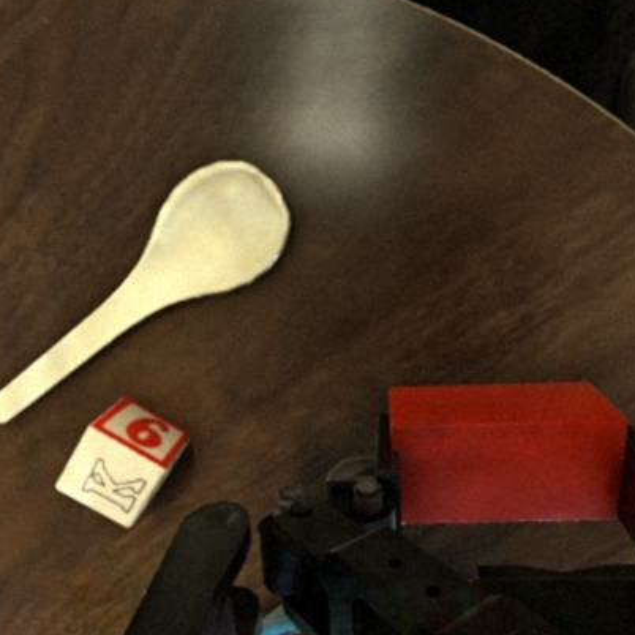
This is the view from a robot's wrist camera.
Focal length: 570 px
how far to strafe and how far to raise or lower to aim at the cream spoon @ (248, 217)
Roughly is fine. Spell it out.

Left by eight centimetres and up by six centimetres.

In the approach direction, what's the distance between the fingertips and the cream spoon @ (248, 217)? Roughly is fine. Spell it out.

Four centimetres.

